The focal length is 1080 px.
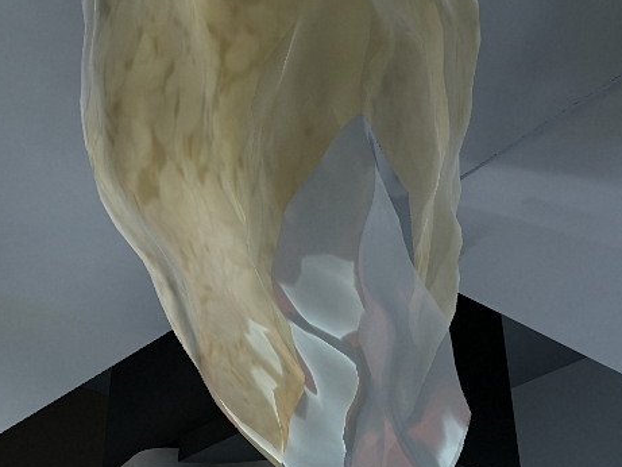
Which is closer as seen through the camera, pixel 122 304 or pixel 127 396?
pixel 122 304

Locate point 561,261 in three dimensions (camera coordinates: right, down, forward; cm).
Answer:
(7.6, 0.8, 33.1)

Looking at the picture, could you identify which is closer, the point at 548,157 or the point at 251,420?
the point at 251,420

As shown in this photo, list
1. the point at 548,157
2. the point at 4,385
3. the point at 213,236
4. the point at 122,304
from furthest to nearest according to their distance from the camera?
the point at 4,385
the point at 122,304
the point at 548,157
the point at 213,236

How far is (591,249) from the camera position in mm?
325

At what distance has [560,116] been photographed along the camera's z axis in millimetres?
273

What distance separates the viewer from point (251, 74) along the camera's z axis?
10.9 centimetres

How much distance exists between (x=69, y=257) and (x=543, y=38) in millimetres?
156

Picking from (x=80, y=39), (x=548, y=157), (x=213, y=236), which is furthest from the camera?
(x=548, y=157)

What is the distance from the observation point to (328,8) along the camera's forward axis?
0.094 meters

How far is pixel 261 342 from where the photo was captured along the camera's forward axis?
0.475 feet

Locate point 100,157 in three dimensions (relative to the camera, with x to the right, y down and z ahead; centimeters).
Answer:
(-3.1, -1.1, 16.0)

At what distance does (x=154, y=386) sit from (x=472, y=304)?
16.1 centimetres

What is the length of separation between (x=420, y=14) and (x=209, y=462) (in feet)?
1.172

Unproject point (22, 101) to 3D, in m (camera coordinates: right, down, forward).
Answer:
(-0.071, -0.032, 0.265)

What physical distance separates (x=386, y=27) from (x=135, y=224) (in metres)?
0.082

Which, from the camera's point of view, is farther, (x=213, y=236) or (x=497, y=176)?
(x=497, y=176)

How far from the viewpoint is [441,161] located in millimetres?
133

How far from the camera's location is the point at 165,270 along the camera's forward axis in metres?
0.172

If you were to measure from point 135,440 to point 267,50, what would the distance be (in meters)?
0.419

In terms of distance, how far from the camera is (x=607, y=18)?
244 millimetres

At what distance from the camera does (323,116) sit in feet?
0.291

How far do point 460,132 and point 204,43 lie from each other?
40 millimetres
